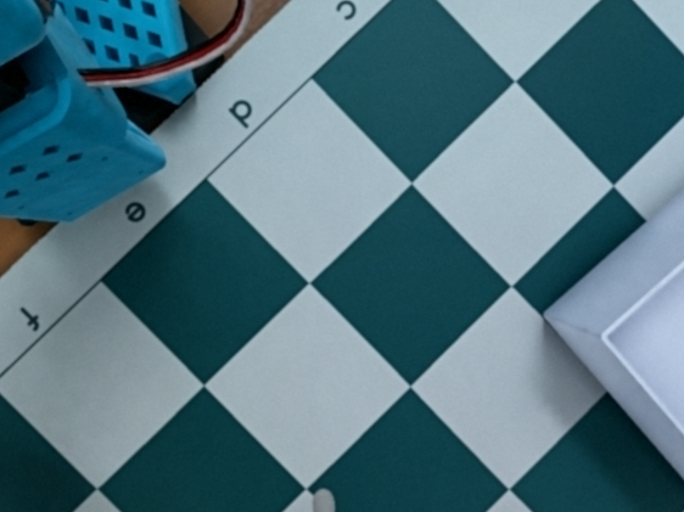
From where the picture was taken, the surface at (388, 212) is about 0.223 metres away.
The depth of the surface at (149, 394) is 0.224 metres.
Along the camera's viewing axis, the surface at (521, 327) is 0.226 metres out.
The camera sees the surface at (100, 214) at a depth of 0.220 metres.
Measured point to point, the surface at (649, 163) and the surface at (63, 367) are 0.244 metres apart.
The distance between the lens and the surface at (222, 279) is 0.222 metres.
